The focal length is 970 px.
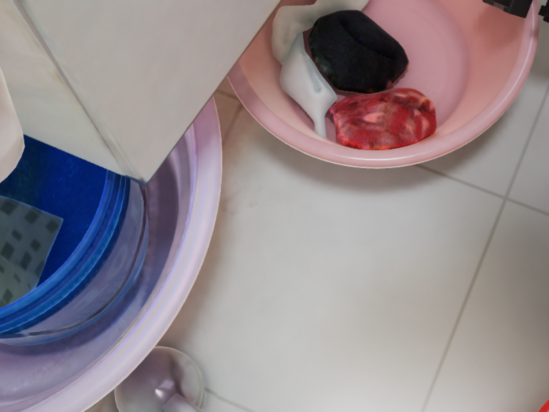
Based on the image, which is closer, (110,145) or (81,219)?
(110,145)

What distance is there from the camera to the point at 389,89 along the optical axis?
102.2cm

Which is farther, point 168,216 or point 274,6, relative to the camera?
point 168,216

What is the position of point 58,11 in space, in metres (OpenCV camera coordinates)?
(-0.108, -0.097, 0.485)

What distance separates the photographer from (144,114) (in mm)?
639

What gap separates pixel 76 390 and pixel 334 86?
435 millimetres

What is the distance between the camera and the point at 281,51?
1.04 metres

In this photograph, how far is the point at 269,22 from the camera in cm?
104.0

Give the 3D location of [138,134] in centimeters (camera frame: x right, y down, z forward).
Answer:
(-9.1, -4.7, 64.9)

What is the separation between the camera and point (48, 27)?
0.48 meters

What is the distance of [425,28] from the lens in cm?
107.4

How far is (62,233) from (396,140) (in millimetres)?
362

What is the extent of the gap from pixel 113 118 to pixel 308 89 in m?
0.45

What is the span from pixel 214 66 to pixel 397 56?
1.220 ft

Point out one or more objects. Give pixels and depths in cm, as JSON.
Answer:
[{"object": "black cloth", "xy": [335, 36], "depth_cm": 103.0}]

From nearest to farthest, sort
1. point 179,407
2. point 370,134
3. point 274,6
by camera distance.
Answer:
point 274,6
point 179,407
point 370,134

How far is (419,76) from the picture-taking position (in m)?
1.06

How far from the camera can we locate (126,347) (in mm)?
800
